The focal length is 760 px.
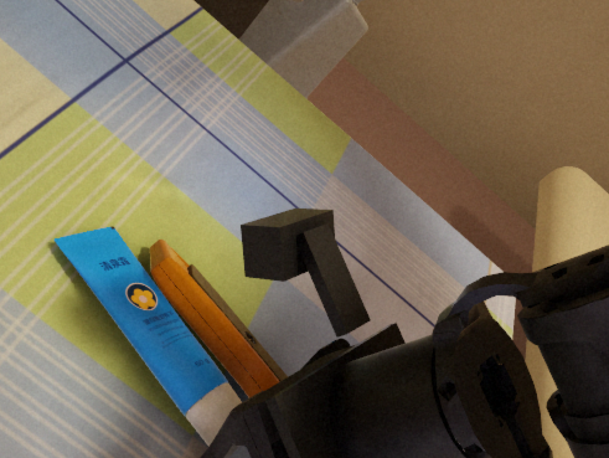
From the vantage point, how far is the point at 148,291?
42.2cm

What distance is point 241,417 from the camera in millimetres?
324

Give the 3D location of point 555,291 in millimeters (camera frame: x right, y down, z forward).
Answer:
(87, 21, 264)

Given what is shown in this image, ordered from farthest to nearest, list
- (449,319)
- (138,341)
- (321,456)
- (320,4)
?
1. (320,4)
2. (138,341)
3. (321,456)
4. (449,319)

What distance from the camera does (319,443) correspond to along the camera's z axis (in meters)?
0.312

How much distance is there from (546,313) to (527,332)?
0.014 metres

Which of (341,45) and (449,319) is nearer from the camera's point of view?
(449,319)

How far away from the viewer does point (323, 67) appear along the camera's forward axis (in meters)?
1.076

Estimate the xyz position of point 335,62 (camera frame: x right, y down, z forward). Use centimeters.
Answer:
(4.5, -23.9, 108.3)

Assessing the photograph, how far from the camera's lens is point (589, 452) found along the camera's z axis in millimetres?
257

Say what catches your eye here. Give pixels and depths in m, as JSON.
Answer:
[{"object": "orange utility knife", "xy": [253, 360], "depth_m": 0.421}, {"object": "blue cream tube", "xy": [103, 266], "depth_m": 0.417}]

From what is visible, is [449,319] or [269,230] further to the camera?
[269,230]

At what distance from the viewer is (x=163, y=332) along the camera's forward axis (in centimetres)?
40.3

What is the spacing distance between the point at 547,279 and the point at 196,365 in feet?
0.653

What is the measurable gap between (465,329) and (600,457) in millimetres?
65

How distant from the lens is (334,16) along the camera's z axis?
0.973 metres

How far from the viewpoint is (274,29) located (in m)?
0.994
